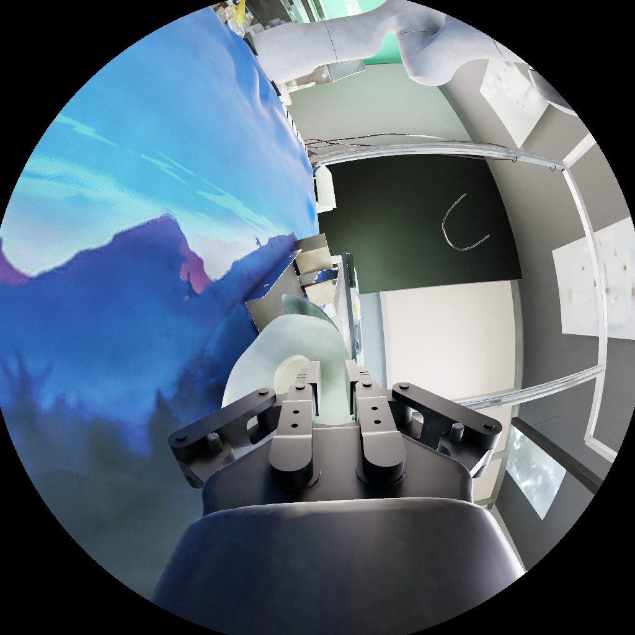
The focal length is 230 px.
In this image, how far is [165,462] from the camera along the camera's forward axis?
0.342ft

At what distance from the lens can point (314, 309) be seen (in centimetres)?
20.0

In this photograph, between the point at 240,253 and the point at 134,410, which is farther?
the point at 240,253

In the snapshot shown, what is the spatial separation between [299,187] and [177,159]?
38.9 cm

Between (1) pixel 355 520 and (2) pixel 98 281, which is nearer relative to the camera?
(1) pixel 355 520

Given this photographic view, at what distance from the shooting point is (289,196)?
1.320ft

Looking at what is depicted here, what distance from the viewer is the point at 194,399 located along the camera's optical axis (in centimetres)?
14.5

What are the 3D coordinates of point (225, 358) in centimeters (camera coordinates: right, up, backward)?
(-8.3, -3.6, -19.0)

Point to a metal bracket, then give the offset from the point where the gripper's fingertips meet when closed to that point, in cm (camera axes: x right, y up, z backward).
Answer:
(280, 278), offset (-6.4, 9.8, -17.6)

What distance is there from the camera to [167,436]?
0.11 m

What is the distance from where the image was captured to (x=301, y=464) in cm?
5.1

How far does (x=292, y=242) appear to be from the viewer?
397 millimetres

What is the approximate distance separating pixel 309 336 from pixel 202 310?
0.293ft

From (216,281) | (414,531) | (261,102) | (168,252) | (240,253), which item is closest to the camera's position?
(414,531)

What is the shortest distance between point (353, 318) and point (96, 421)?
127.5 centimetres

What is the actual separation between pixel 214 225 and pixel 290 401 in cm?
17.5

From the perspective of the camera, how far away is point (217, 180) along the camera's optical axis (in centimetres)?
18.6

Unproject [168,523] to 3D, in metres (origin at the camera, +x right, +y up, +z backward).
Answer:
(-0.100, -0.139, -0.084)
